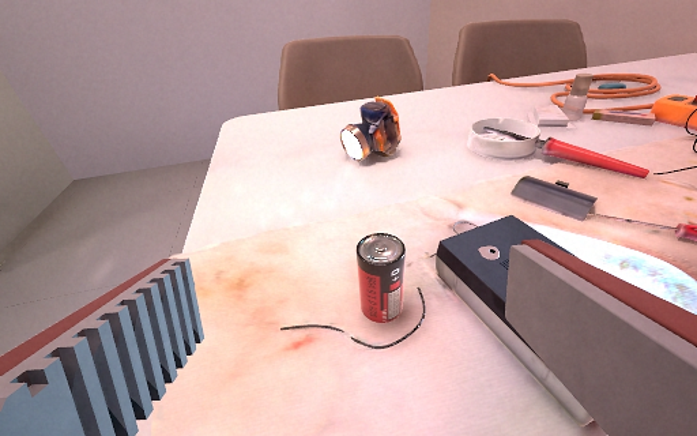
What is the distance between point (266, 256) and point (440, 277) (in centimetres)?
15.4

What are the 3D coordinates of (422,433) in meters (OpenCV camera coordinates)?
(0.039, 0.115, 0.167)

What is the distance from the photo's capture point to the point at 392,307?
0.215 meters

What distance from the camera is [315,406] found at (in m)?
0.182

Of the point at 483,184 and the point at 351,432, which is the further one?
the point at 483,184

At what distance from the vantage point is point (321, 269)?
271 mm

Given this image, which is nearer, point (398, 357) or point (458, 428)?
point (458, 428)

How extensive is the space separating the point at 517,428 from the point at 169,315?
7.36 inches

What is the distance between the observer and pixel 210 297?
254mm

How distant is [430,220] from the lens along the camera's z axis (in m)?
0.315

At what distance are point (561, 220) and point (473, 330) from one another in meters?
0.165

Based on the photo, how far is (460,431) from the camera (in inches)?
6.57

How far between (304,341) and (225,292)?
85 mm

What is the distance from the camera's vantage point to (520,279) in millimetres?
65

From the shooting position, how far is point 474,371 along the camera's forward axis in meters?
0.192

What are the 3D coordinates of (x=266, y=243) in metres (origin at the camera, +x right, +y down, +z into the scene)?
(-0.080, 0.024, 0.305)

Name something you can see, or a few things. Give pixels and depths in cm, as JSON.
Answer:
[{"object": "red battery", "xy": [390, 277], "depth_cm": 19.6}, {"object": "dark grey curved shell", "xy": [538, 192], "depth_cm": 32.3}, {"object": "white rectangular block", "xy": [557, 116], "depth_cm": 48.5}, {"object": "headlamp", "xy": [372, 128], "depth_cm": 41.4}, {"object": "red handled soldering iron", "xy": [560, 150], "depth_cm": 38.3}, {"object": "orange cable", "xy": [599, 93], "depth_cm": 57.2}]

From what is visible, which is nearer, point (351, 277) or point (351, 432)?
point (351, 432)
